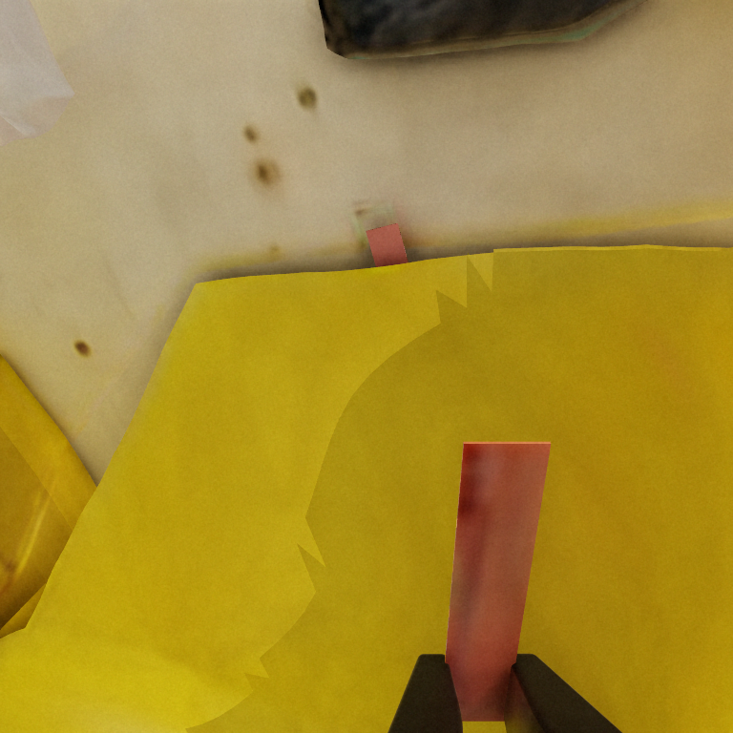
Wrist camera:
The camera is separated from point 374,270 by 179mm.
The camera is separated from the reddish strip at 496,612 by 80mm.
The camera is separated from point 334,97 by 172mm.
